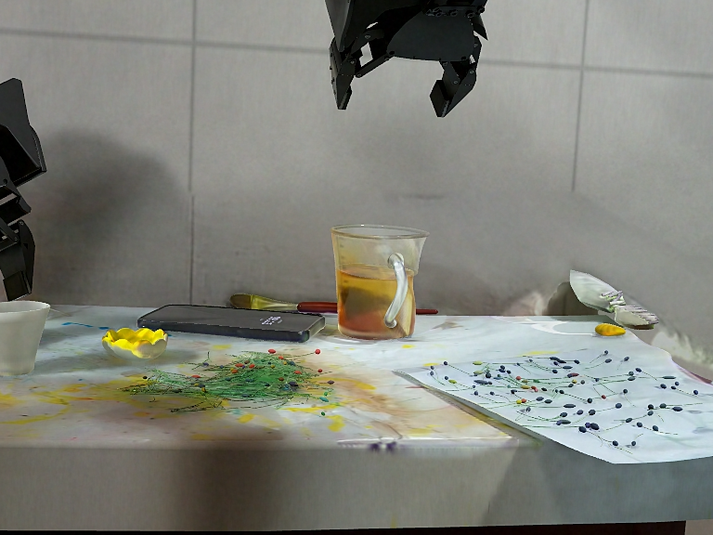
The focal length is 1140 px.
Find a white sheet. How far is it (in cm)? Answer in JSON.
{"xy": [558, 397], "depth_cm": 86.9}
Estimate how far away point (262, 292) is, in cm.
117.5
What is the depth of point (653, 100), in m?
1.201
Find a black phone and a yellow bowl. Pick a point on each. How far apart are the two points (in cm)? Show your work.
Black phone: pixel (242, 324), depth ~ 105.6 cm
Yellow bowl: pixel (131, 345), depth ~ 91.9 cm
Gap in the image plane ~ 6.8 cm
Depth gap = 105.6 - 91.9 = 13.7 cm
Distance = sqrt(gap in the image plane**2 + depth gap**2) = sqrt(6.8**2 + 13.7**2) = 15.3 cm
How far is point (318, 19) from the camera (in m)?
1.141
